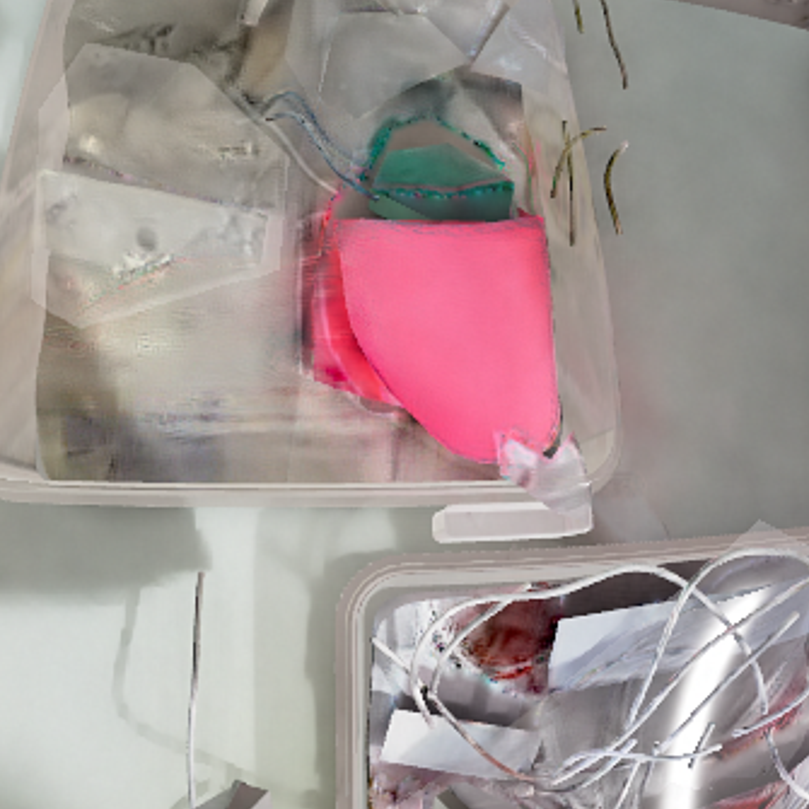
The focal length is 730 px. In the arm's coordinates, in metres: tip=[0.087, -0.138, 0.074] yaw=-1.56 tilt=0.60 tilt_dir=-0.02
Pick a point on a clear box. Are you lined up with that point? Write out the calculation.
Clear box: at (583, 447)
Going straight down, the gripper lands at: (339, 714)
Gap right in the image ≈ 0.057 m
Gap up in the image ≈ 0.055 m
Image right, in the arm's axes = (cos(yaw), sin(yaw)) = (cos(-1.56), sin(-1.56)) = (0.011, -1.000)
Image up, in the arm's axes = (-sin(yaw), cos(yaw)) = (1.000, 0.011)
Move = gap right × image right + gap up × image up = 0.057 × (0.011, -1.000) + 0.055 × (1.000, 0.011) = (0.056, -0.056) m
New position = tip + move = (0.087, -0.138) + (0.056, -0.056) = (0.143, -0.194) m
Length of the move = √(0.056² + (-0.056)²) = 0.079 m
Lined up (within 0.02 m)? 0.079 ≥ 0.02, so no
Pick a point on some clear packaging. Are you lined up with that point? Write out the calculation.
Clear packaging: at (138, 126)
Going straight down, the gripper lands at: (339, 714)
Gap right in the image ≈ -0.049 m
Gap up in the image ≈ 0.134 m
Image right, in the arm's axes = (cos(yaw), sin(yaw)) = (cos(-1.56), sin(-1.56)) = (0.011, -1.000)
Image up, in the arm's axes = (-sin(yaw), cos(yaw)) = (1.000, 0.011)
Move = gap right × image right + gap up × image up = -0.049 × (0.011, -1.000) + 0.134 × (1.000, 0.011) = (0.133, 0.050) m
New position = tip + move = (0.087, -0.138) + (0.133, 0.050) = (0.220, -0.088) m
Length of the move = √(0.133² + 0.050²) = 0.142 m
Lined up (within 0.02 m)? 0.142 ≥ 0.02, so no
